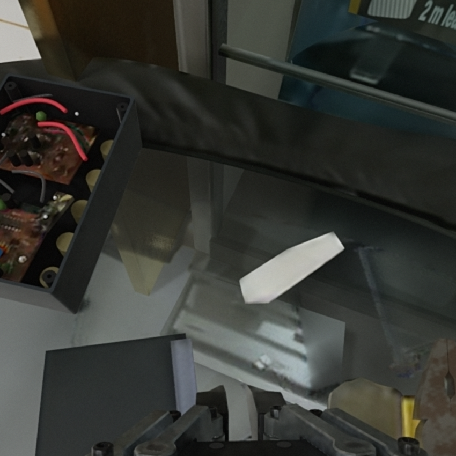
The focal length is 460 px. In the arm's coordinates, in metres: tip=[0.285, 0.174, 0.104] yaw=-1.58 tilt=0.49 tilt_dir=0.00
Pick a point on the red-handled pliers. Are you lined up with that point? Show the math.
Red-handled pliers: at (452, 416)
Where the gripper would land: (231, 403)
Offset right in the picture ~ 0.114 m
Offset up in the picture ~ -0.012 m
Picture right, in the arm's axes = (cos(yaw), sin(yaw)) = (cos(-1.58), sin(-1.58)) = (-0.009, -1.000)
Picture up, in the arm's axes = (-sin(yaw), cos(yaw)) = (1.000, -0.009)
Move = offset right * picture right + offset up * picture up = 0.114 * (-0.009, -1.000) + (-0.012) * (1.000, -0.009) = (-0.013, -0.114) m
Goal = tip + move = (0.285, 0.174) + (-0.013, -0.114) = (0.272, 0.060) m
Distance to move = sqrt((-0.013)**2 + (-0.114)**2) = 0.115 m
Lined up (within 0.02 m)? 0.115 >= 0.02, so no
